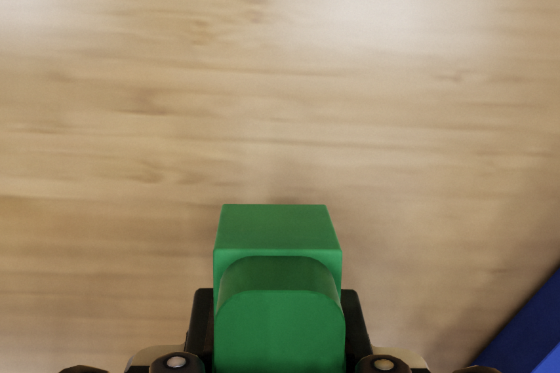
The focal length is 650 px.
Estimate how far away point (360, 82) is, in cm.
21.5
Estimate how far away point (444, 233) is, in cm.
22.8
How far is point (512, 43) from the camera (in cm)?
21.2
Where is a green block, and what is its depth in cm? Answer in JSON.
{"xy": [257, 292], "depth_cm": 13.6}
